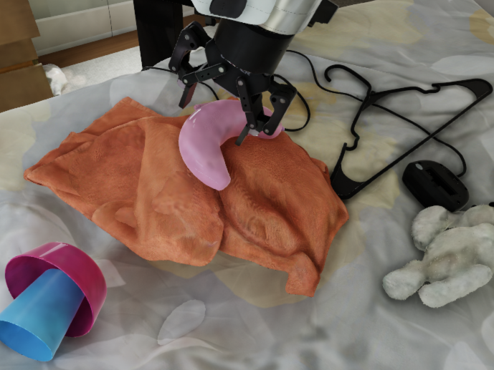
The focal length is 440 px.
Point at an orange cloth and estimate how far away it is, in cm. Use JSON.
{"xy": [123, 168], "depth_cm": 67.3}
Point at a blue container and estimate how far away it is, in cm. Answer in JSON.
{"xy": [37, 334], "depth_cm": 46.0}
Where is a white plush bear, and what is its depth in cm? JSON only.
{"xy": [459, 257], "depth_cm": 55.6}
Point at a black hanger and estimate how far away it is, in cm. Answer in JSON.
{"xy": [350, 186], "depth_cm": 67.0}
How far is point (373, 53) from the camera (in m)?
0.879
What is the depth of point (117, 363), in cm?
53.0
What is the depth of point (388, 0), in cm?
104.9
